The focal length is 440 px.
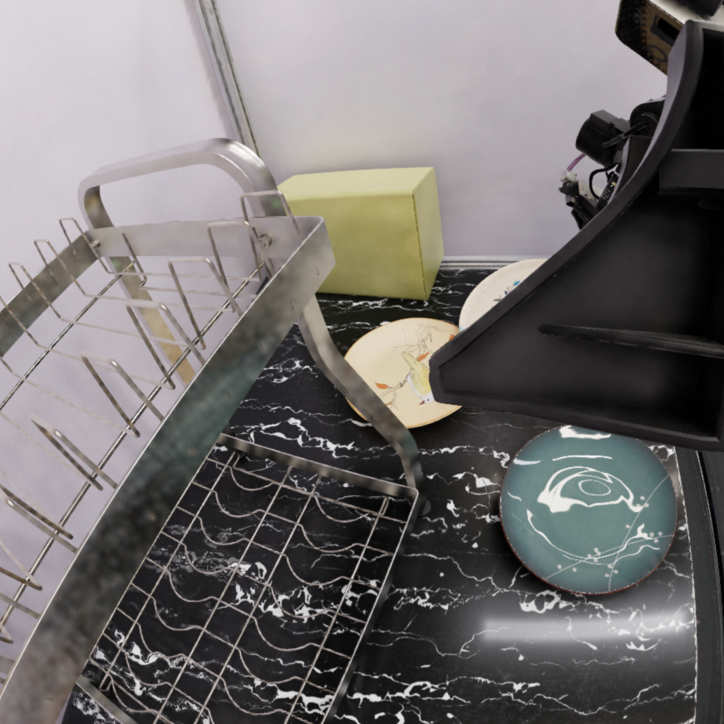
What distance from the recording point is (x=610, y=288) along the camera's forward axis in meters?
0.094

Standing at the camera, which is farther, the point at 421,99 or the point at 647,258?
the point at 421,99

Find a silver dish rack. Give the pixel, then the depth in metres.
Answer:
(93, 608), 0.115 metres

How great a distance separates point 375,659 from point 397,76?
32.63 inches

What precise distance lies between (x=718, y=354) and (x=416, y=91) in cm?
73.5

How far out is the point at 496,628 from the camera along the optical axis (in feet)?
1.218

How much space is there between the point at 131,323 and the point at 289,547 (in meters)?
0.369

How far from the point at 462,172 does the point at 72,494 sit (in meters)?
0.809

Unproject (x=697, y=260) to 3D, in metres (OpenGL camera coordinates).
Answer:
(0.082, 0.024, -0.082)

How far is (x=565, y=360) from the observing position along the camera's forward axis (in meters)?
0.103

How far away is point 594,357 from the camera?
9.9 cm

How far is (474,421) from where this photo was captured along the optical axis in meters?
0.553

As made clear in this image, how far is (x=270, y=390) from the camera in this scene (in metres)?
0.658

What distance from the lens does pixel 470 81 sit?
608 mm

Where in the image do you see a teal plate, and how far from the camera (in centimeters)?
(588, 499), 43.4 centimeters

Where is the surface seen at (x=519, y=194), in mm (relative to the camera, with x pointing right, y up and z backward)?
(298, 316, -745)

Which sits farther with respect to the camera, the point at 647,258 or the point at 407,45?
the point at 407,45

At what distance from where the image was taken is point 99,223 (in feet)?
1.045

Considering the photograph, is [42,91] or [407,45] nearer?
[42,91]
